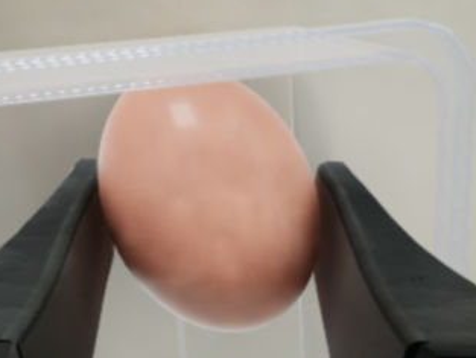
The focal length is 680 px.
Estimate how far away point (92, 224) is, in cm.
13.1
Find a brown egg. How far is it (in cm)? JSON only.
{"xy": [193, 159], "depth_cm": 11.8}
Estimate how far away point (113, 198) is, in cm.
12.6
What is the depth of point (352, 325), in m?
0.114
